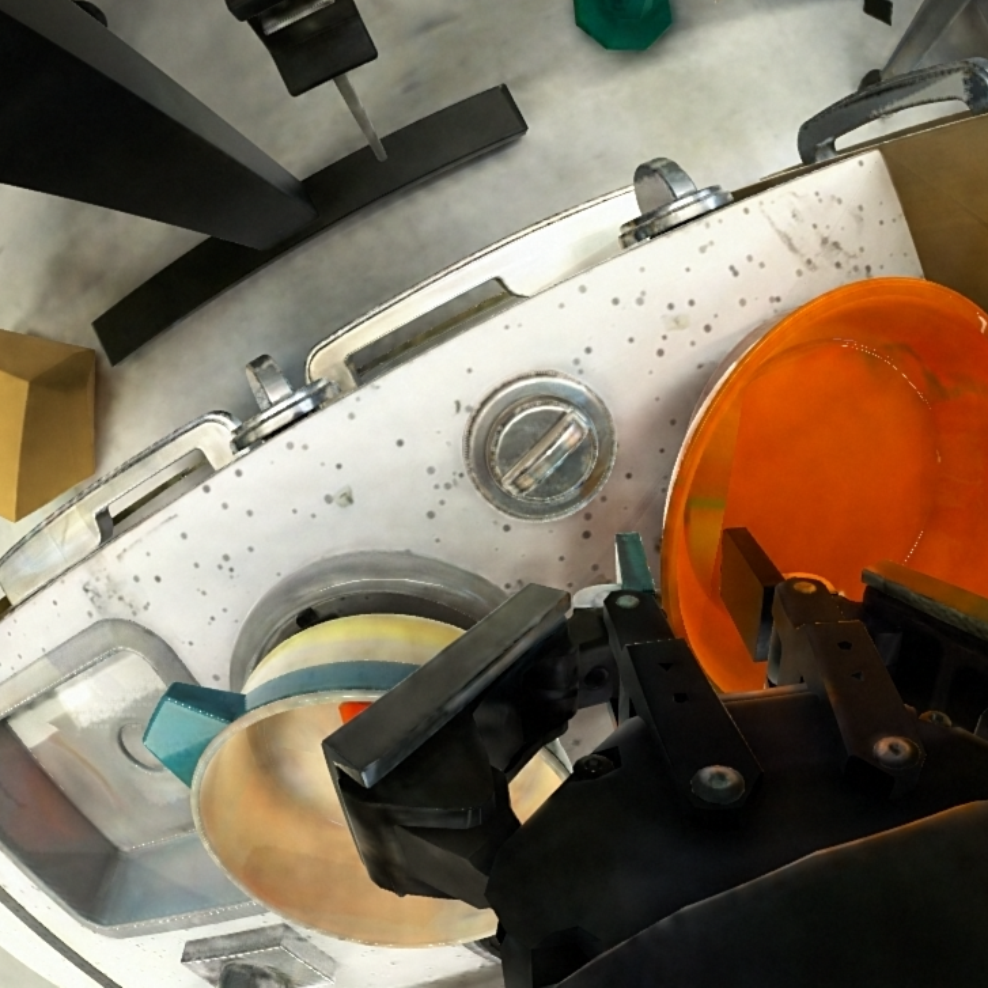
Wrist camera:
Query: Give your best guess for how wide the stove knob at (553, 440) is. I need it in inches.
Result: About 1.5 in
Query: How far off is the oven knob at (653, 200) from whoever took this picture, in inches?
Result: About 9.8 in
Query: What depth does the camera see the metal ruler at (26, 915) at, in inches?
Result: About 9.5 in
